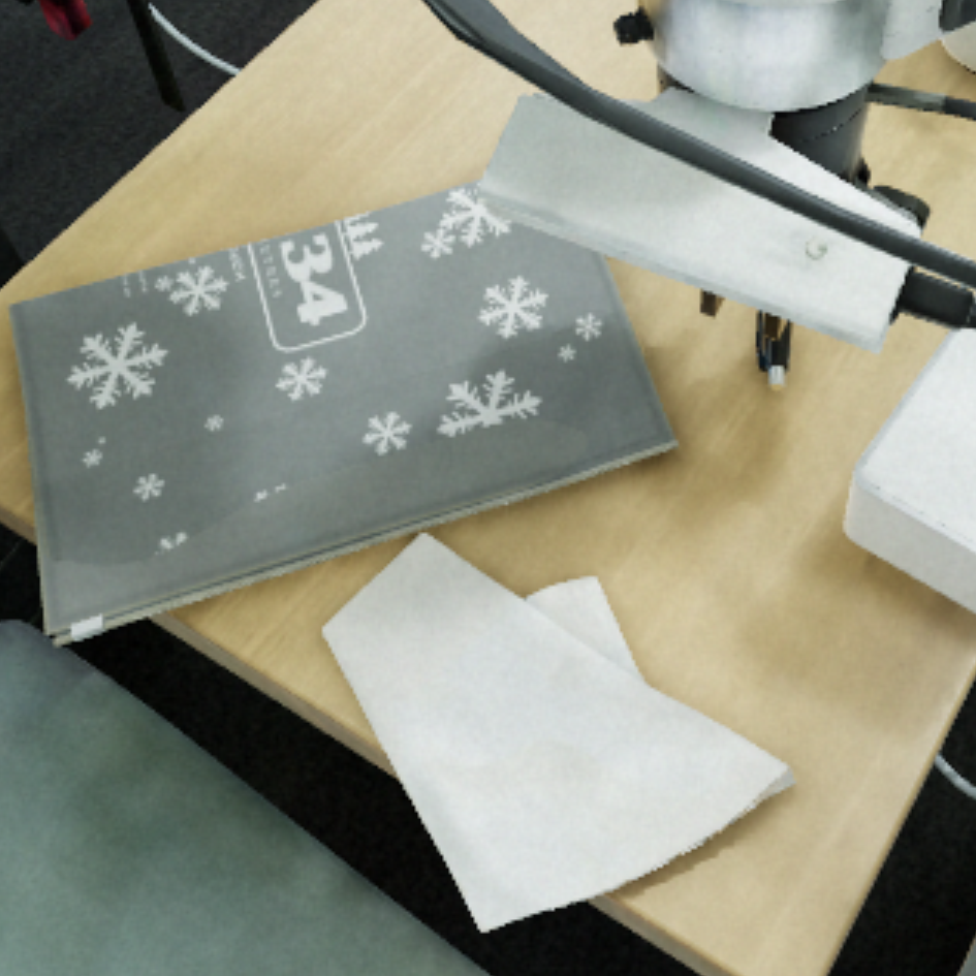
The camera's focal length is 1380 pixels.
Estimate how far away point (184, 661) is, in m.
1.325
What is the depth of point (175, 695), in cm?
130.7
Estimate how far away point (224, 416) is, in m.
0.605
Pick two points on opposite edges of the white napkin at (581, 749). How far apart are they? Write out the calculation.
True size ≈ 13.2 cm
Edges: (491, 579), (647, 873)
Apparent size = √((647 − 491)² + (873 − 579)²) = 333 px
